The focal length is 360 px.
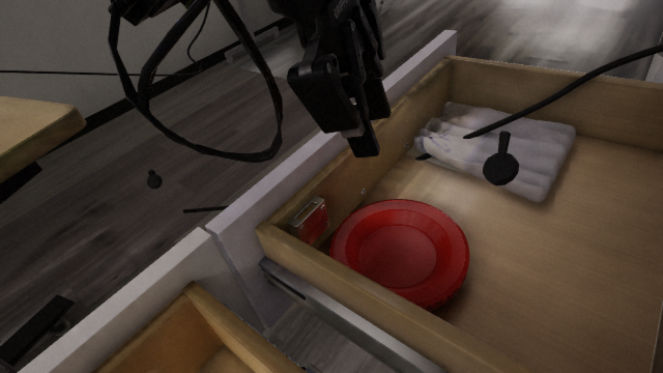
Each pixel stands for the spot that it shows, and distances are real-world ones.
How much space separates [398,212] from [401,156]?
12.1cm

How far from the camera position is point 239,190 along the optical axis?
63.74 inches

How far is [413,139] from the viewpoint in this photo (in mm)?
494

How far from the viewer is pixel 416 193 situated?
429 mm

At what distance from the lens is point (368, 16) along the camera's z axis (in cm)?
29.9

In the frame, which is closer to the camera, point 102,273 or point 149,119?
point 149,119

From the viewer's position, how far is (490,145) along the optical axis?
43.9 cm

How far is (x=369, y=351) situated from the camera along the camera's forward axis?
0.958ft

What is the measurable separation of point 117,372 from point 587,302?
1.206 feet

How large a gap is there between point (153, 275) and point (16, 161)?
0.170 metres

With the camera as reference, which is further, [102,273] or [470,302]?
[102,273]

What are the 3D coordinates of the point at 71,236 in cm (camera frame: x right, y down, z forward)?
(-112.5, 21.8, 155.8)

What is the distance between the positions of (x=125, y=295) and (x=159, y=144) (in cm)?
198.6

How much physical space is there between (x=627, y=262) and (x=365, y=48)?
0.301m

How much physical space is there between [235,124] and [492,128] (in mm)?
1811

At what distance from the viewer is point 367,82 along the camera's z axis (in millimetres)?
312

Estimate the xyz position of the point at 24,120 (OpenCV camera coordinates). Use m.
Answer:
(-0.292, -0.063, 0.342)

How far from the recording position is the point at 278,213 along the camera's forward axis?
32.7cm

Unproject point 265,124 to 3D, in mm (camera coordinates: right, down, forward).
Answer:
(-368, -345, 2014)

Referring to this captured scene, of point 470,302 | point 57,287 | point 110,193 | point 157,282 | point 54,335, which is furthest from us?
point 110,193

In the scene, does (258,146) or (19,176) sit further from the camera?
(258,146)

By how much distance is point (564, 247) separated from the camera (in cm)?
34.5

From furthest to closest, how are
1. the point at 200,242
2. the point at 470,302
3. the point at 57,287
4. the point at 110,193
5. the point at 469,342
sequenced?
the point at 110,193
the point at 57,287
the point at 470,302
the point at 200,242
the point at 469,342
